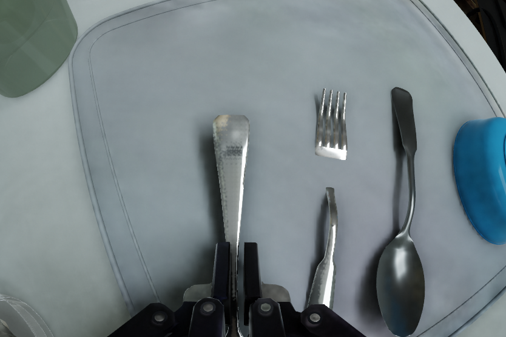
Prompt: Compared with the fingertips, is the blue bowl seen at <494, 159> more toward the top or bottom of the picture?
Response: top

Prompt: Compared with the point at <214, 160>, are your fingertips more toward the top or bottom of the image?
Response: bottom

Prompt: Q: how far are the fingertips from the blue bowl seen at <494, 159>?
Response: approx. 7.8 inches

